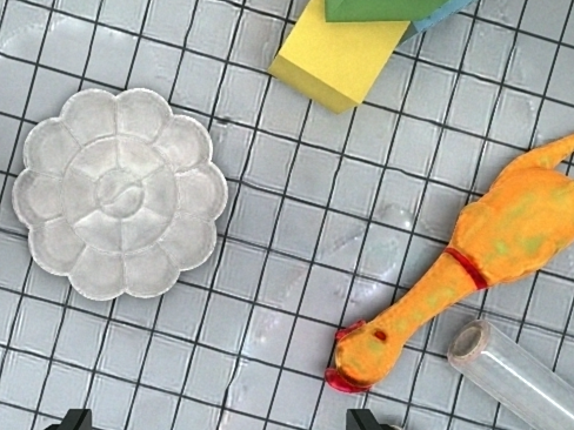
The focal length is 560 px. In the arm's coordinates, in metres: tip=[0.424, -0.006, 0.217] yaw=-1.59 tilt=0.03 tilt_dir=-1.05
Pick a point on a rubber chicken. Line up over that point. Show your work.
Rubber chicken: at (504, 246)
Going straight down, the gripper lands at: (207, 277)
Offset right in the picture ≈ 0.223 m
Offset up in the picture ≈ 0.035 m
Picture right, in the arm's axes = (cos(yaw), sin(yaw)) = (cos(-1.59), sin(-1.59)) = (-0.019, -1.000)
Picture up, in the arm's axes = (-sin(yaw), cos(yaw)) = (1.000, -0.019)
Move = offset right × picture right + offset up × picture up = 0.223 × (-0.019, -1.000) + 0.035 × (1.000, -0.019) = (0.031, -0.224) m
New position = tip + move = (0.424, -0.006) + (0.031, -0.224) = (0.455, -0.230) m
Distance to move = √(0.031² + (-0.224)²) = 0.226 m
Already lined up (within 0.02 m)? 0.226 ≥ 0.02, so no
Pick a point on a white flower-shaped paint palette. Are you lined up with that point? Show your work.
White flower-shaped paint palette: at (78, 190)
Going straight down, the gripper lands at: (207, 277)
Offset right in the picture ≈ -0.108 m
Offset up in the picture ≈ 0.074 m
Picture right, in the arm's axes = (cos(yaw), sin(yaw)) = (cos(-1.59), sin(-1.59)) = (-0.019, -1.000)
Picture up, in the arm's axes = (-sin(yaw), cos(yaw)) = (1.000, -0.019)
Move = offset right × picture right + offset up × picture up = -0.108 × (-0.019, -1.000) + 0.074 × (1.000, -0.019) = (0.076, 0.107) m
New position = tip + move = (0.424, -0.006) + (0.076, 0.107) = (0.500, 0.101) m
Distance to move = √(0.076² + 0.107²) = 0.131 m
Lined up (within 0.02 m)? 0.131 ≥ 0.02, so no
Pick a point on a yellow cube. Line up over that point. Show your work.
Yellow cube: at (339, 85)
Going straight down, the gripper lands at: (207, 277)
Offset right in the picture ≈ 0.094 m
Offset up in the picture ≈ 0.153 m
Picture right, in the arm's axes = (cos(yaw), sin(yaw)) = (cos(-1.59), sin(-1.59)) = (-0.019, -1.000)
Picture up, in the arm's axes = (-sin(yaw), cos(yaw)) = (1.000, -0.019)
Move = offset right × picture right + offset up × picture up = 0.094 × (-0.019, -1.000) + 0.153 × (1.000, -0.019) = (0.151, -0.097) m
New position = tip + move = (0.424, -0.006) + (0.151, -0.097) = (0.575, -0.103) m
Distance to move = √(0.151² + (-0.097)²) = 0.179 m
Already lined up (within 0.02 m)? 0.179 ≥ 0.02, so no
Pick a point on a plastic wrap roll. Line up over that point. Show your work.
Plastic wrap roll: at (553, 400)
Going straight down, the gripper lands at: (207, 277)
Offset right in the picture ≈ 0.273 m
Offset up in the picture ≈ -0.089 m
Picture right, in the arm's axes = (cos(yaw), sin(yaw)) = (cos(-1.59), sin(-1.59)) = (-0.019, -1.000)
Picture up, in the arm's axes = (-sin(yaw), cos(yaw)) = (1.000, -0.019)
Move = offset right × picture right + offset up × picture up = 0.273 × (-0.019, -1.000) + (-0.089) × (1.000, -0.019) = (-0.094, -0.271) m
New position = tip + move = (0.424, -0.006) + (-0.094, -0.271) = (0.330, -0.277) m
Distance to move = √((-0.094)² + (-0.271)²) = 0.287 m
Already lined up (within 0.02 m)? 0.287 ≥ 0.02, so no
